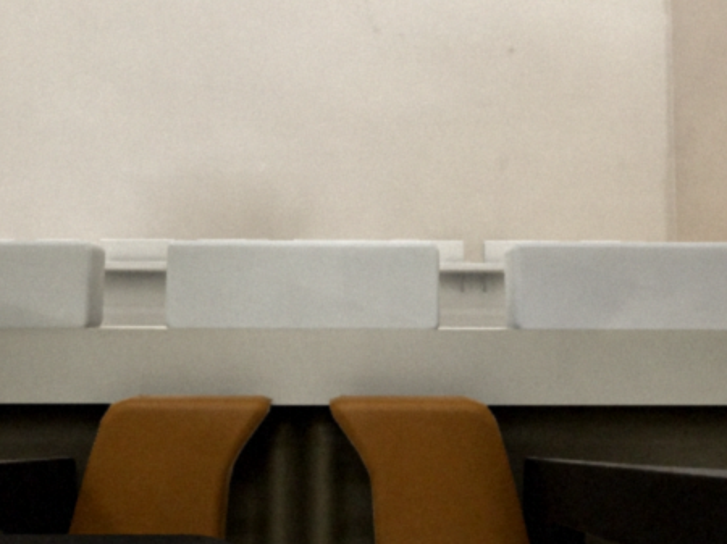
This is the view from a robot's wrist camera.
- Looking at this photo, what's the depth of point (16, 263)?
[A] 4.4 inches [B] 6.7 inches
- A
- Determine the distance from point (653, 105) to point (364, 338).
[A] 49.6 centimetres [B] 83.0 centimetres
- A
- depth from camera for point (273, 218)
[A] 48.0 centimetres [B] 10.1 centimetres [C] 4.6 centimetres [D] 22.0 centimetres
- A
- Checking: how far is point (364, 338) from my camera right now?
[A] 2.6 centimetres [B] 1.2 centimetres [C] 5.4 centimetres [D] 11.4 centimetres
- D
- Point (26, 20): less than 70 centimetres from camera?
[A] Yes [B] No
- A
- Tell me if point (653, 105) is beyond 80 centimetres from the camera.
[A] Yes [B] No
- B
